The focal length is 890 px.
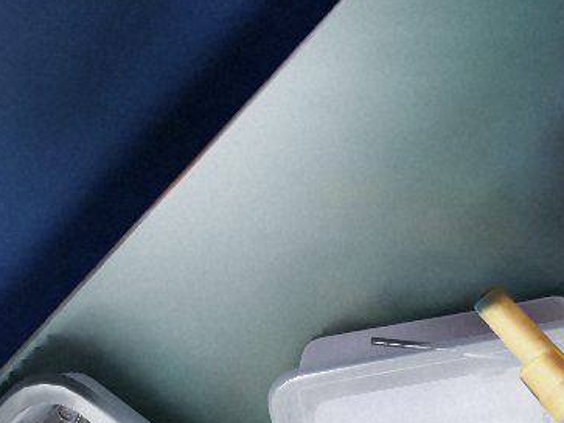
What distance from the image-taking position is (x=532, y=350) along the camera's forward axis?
31.8cm

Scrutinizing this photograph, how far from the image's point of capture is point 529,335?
1.050 ft

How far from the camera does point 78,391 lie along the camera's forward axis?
0.407m

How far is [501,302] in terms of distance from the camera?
326 mm

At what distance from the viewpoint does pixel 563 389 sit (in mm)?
309
